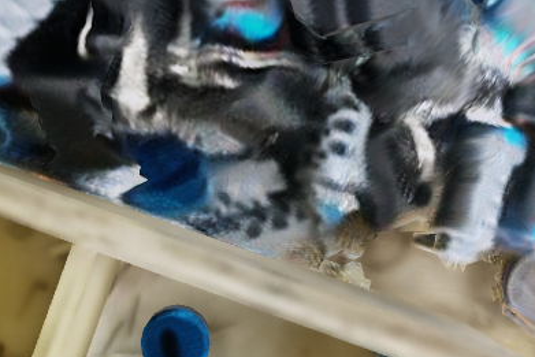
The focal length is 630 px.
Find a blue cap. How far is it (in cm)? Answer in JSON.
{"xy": [173, 328], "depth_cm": 14.0}
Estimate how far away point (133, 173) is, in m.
0.143
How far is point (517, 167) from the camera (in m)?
0.142
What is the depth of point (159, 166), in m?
0.130
